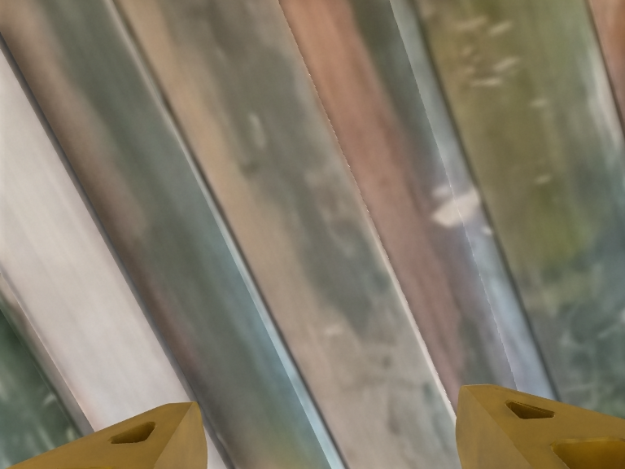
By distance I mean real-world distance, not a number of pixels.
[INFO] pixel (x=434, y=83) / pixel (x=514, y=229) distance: 60 mm.
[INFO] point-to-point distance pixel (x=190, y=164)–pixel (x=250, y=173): 23 mm.
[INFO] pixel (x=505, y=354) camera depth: 214 mm.
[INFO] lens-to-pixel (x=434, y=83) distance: 186 mm.
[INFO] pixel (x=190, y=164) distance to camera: 201 mm.
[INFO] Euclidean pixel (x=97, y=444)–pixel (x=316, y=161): 134 mm.
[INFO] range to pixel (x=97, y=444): 76 mm.
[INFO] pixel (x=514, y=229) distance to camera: 197 mm.
